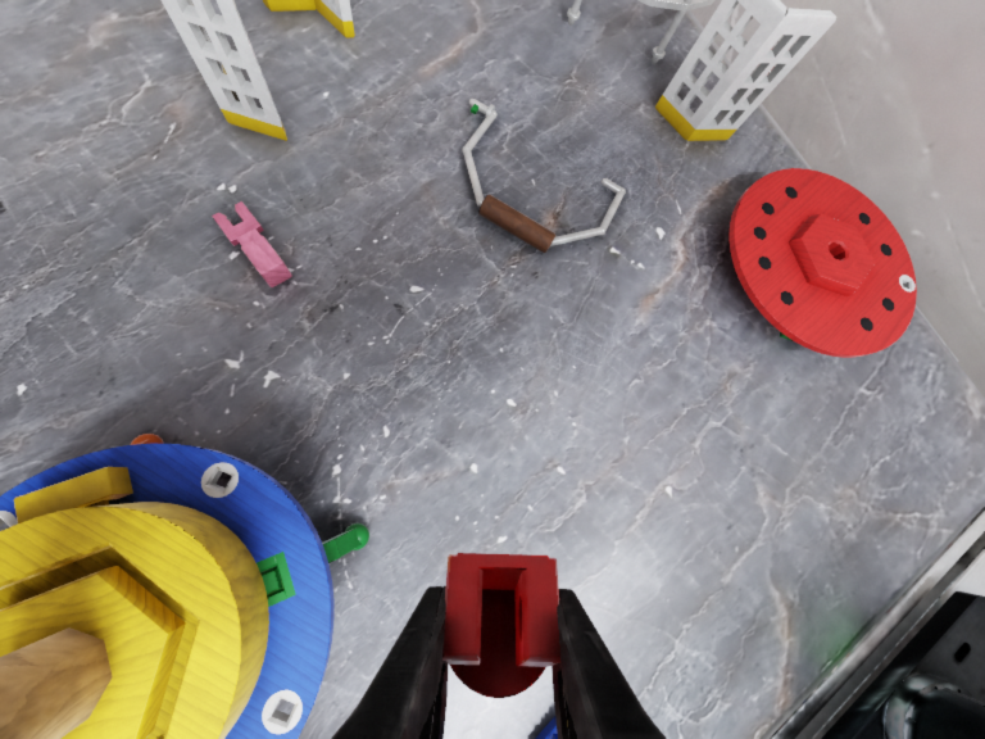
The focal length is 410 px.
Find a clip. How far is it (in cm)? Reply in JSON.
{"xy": [249, 235], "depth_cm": 27.5}
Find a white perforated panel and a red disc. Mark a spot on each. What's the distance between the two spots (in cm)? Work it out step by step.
White perforated panel: at (761, 81), depth ~ 32.3 cm
Red disc: at (806, 229), depth ~ 31.9 cm
Gap across the image ~ 12.2 cm
Depth gap = 32.3 - 31.9 = 0.4 cm
Distance = sqrt(gap across the image**2 + depth gap**2) = sqrt(12.2**2 + 0.4**2) = 12.2 cm
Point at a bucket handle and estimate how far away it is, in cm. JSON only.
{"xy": [493, 205], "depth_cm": 30.3}
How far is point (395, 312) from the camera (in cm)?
28.7
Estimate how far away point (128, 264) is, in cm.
26.5
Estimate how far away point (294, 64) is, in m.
0.325
